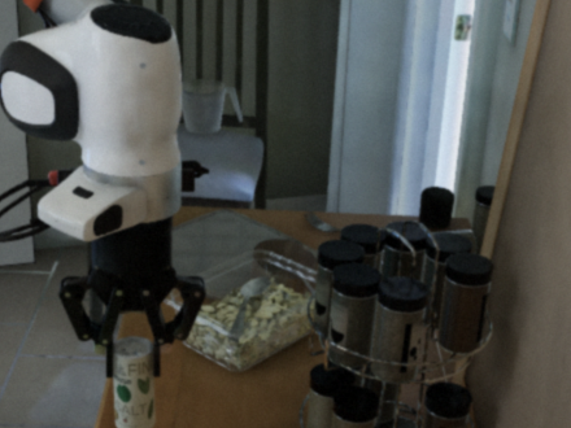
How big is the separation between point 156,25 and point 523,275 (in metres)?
0.407

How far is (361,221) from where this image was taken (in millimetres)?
1667

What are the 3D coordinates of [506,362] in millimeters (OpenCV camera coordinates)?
(209, 141, 1048)

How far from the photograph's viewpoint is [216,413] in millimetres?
1197

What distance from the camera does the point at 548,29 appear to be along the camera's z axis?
1.040 m

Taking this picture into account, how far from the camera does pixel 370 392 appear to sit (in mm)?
1067

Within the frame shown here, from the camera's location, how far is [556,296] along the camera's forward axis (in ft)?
3.008

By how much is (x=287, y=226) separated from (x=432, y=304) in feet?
2.013

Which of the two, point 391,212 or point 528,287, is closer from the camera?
point 528,287

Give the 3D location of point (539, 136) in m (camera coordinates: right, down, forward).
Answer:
(0.233, -0.071, 1.027)

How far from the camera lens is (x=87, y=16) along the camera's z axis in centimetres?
91.3

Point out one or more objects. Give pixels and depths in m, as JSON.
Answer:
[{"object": "measuring jug", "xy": [200, 103], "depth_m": 2.970}, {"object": "white patterned cylinder shaker", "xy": [135, 384], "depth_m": 1.053}, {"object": "chair", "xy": [232, 186], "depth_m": 2.750}]

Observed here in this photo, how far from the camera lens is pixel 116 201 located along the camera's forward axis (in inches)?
36.48

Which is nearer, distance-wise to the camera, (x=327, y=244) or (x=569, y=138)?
(x=569, y=138)

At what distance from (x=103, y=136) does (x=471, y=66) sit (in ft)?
2.905

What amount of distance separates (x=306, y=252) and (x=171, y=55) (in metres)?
0.593

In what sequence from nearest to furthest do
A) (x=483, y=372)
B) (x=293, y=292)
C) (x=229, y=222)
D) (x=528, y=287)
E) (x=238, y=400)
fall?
(x=528, y=287) → (x=483, y=372) → (x=238, y=400) → (x=293, y=292) → (x=229, y=222)

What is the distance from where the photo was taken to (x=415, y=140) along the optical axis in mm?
2589
